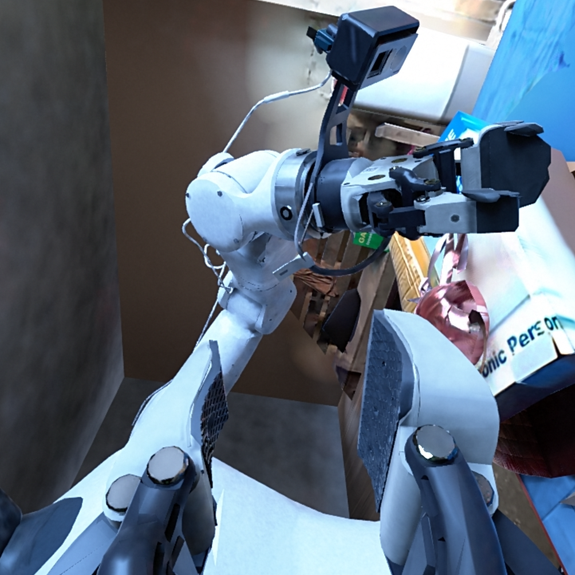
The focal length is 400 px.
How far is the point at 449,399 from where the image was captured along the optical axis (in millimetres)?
83

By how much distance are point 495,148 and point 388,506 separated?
271mm

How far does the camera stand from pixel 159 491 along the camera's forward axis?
0.242 ft

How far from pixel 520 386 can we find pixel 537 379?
0.02m

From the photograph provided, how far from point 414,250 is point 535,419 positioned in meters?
0.24

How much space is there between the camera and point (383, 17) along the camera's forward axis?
26.2 cm

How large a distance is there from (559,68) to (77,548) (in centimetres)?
66.2

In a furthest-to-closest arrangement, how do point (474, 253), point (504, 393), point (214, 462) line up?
point (214, 462) → point (474, 253) → point (504, 393)

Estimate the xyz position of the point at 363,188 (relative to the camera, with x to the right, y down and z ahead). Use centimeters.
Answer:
(5.3, -6.9, 28.4)

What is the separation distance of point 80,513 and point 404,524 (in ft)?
1.64

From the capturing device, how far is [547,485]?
424 millimetres

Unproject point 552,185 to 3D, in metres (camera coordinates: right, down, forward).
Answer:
(0.270, -0.104, 0.416)

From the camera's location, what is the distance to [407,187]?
0.857 feet

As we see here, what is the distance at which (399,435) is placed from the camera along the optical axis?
3.30 inches

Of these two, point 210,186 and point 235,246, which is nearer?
point 210,186

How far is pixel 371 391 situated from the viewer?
0.367ft

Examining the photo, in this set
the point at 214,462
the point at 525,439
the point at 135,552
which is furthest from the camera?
the point at 214,462

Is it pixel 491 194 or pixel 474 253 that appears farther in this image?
pixel 474 253

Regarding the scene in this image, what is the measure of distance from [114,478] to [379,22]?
28.1 cm

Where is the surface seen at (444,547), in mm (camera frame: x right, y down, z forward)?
(25, 41, 64)

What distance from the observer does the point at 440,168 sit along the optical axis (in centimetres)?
30.4

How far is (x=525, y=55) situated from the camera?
0.59 metres

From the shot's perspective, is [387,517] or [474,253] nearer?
[387,517]
